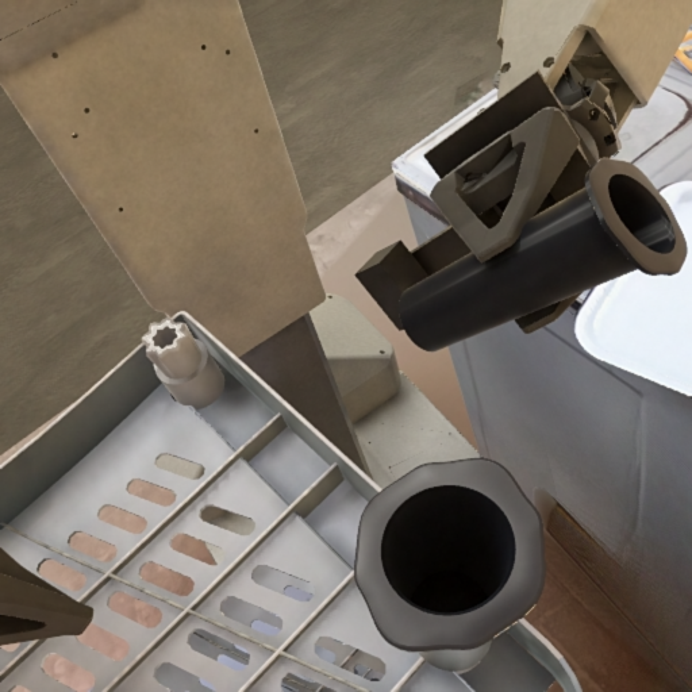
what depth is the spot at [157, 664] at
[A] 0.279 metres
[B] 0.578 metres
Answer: A
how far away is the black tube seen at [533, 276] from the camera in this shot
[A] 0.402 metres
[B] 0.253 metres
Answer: B
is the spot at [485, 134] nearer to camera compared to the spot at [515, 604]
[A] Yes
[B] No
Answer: B
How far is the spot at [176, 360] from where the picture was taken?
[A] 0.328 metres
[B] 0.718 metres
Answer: A
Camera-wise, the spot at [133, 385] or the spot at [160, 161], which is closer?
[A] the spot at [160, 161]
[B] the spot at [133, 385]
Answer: B
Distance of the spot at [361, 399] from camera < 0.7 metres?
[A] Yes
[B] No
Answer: B
